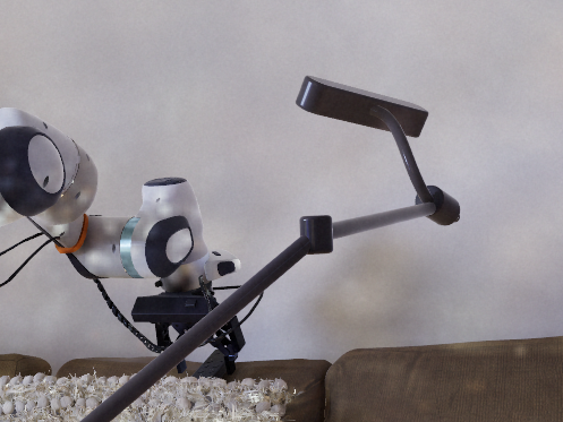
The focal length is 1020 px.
Seen from the camera, the point at (26, 158) lies at a depth of 3.7 ft.
Measured from the camera, the farther of the point at (244, 186) and the point at (192, 229) is the point at (244, 186).
The estimated depth of the point at (48, 397) from the camera is 5.0 ft.
The point at (162, 189) and the point at (374, 418) are 1.6 ft apart.
In this image, the point at (215, 198) is behind the point at (374, 418) by roughly 1.3 ft.
